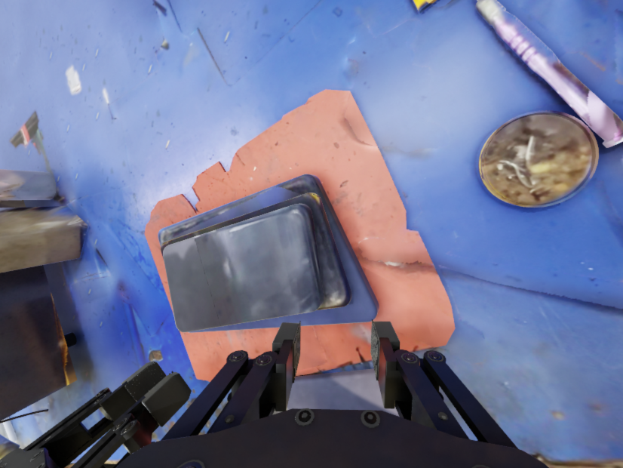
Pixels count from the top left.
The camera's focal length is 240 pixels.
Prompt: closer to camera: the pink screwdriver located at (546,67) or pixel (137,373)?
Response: The pink screwdriver located at (546,67)

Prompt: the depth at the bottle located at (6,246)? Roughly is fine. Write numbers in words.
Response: Twenty-eight centimetres

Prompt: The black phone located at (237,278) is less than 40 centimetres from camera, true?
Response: Yes

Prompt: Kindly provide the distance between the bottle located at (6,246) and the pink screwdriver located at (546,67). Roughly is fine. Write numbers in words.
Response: Forty-six centimetres

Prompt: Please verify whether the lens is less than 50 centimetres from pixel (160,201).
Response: Yes

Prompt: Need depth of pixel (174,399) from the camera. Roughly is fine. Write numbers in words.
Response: Sixteen centimetres

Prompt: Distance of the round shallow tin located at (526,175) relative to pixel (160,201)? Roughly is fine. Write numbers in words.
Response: Thirty centimetres

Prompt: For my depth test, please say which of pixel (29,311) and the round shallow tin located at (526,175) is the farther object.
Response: Pixel (29,311)

